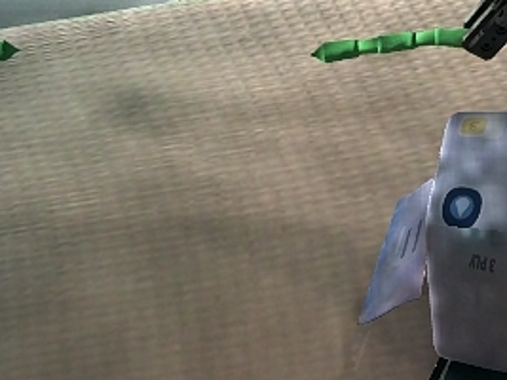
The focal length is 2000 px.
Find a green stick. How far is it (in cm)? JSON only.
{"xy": [373, 46], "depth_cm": 123.3}
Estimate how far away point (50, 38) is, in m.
1.330
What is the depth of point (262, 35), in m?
1.317
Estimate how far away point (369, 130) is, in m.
1.245
